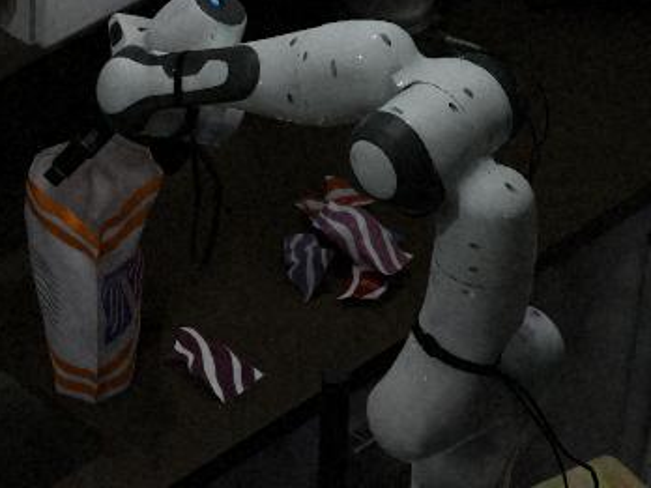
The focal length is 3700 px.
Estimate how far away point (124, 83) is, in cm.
413.5
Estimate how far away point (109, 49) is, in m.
4.966
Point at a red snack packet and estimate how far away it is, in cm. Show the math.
Location: (369, 283)
Endpoints: (348, 279), (385, 291)
Size in pixels = sqrt((385 - 348)^2 + (291 - 279)^2) = 39 px
Physical size: about 4.9 cm
Depth = focal length * physical size / size in pixels = 3700 * 4.9 / 39 = 464.9 cm
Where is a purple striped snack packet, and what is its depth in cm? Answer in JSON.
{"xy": [303, 273], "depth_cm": 468.1}
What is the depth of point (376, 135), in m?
3.846
